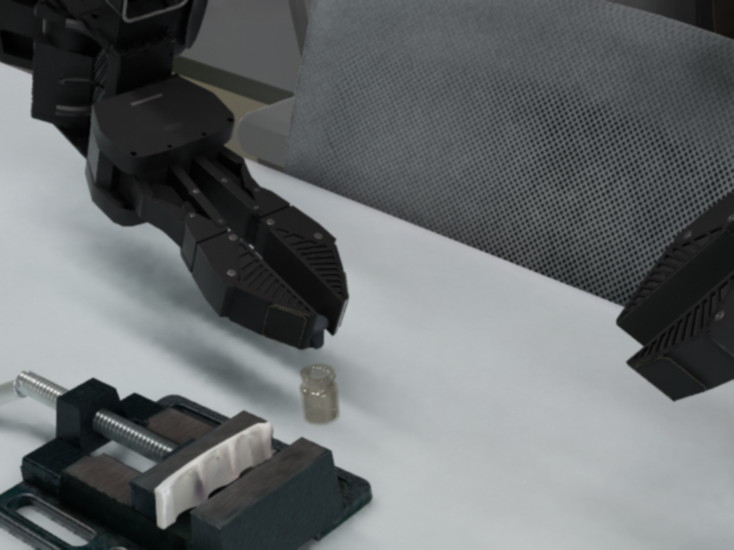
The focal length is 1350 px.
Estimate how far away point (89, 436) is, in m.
0.709
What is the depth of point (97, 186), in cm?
79.4
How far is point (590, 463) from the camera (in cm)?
69.8
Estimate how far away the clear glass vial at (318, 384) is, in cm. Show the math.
Real span ≈ 3.4 cm
Edges: (317, 363), (321, 425)
Span in pixels = √((321 - 317)² + (425 - 363)²) = 62 px
Depth = focal length · real span / span in pixels = 1350 · 3.4 / 62 = 74.0 cm
